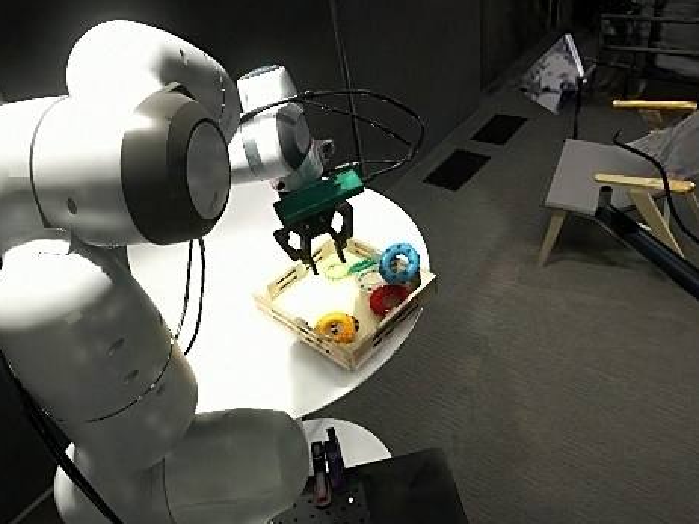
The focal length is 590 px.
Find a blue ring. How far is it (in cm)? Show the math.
Position in the image: (403, 249)
Endpoints: (378, 264), (419, 264)
Apparent size = 419 - 378 = 41 px
Actual size ≈ 9.2 cm
Distance = focal length · actual size / apparent size = 590 · 9.2 / 41 = 132.4 cm
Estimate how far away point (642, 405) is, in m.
2.170
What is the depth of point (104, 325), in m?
0.394
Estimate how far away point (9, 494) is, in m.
2.143
